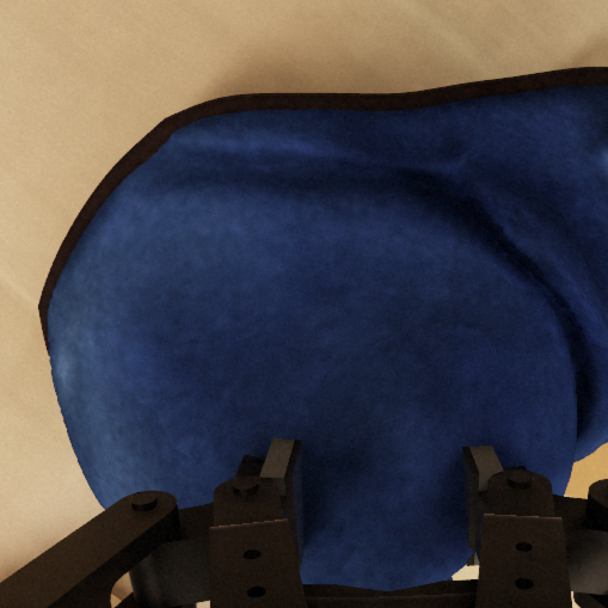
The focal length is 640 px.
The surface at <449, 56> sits 220 mm from the camera.
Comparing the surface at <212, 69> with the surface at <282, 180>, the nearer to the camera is the surface at <282, 180>.
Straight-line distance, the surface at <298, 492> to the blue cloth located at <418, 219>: 79 mm.
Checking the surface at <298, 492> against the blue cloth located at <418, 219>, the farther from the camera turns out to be the blue cloth located at <418, 219>.
